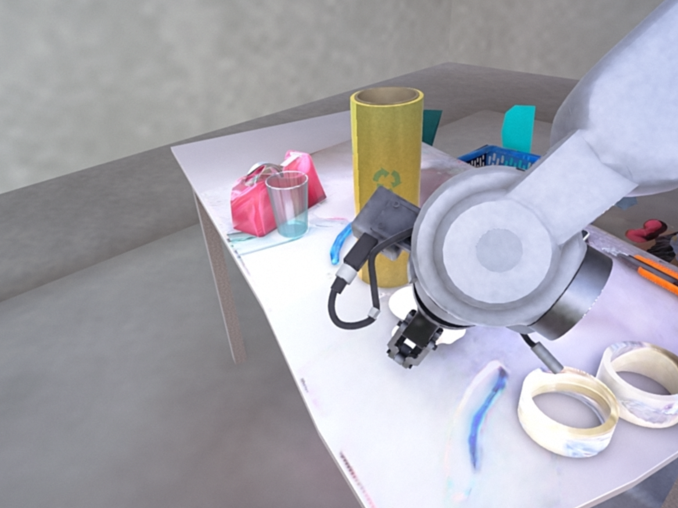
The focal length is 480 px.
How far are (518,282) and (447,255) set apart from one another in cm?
3.7

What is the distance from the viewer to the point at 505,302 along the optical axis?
0.25 meters

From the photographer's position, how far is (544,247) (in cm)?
24.0

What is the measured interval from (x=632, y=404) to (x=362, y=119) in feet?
1.39

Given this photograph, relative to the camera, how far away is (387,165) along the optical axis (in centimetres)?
61.1

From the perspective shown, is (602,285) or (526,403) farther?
(526,403)

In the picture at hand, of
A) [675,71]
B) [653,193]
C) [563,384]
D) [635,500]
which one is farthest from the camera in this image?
[635,500]

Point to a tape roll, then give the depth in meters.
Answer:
(538,384), 0.527 meters

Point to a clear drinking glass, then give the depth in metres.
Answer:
(283, 192), 0.793 metres

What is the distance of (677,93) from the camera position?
0.22 metres

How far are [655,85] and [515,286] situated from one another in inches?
4.28

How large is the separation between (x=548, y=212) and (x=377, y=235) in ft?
0.46

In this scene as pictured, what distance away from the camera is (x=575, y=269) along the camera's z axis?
256mm

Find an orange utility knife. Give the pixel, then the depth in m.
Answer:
(668, 278), 0.687 m

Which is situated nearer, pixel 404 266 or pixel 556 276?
pixel 556 276

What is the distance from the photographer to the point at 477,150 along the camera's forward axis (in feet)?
4.82

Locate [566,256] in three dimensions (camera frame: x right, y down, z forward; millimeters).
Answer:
(118, 1, 254)

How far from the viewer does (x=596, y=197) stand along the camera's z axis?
235 mm

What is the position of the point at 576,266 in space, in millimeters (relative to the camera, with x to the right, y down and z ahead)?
(124, 6, 255)

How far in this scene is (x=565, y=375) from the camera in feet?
1.72
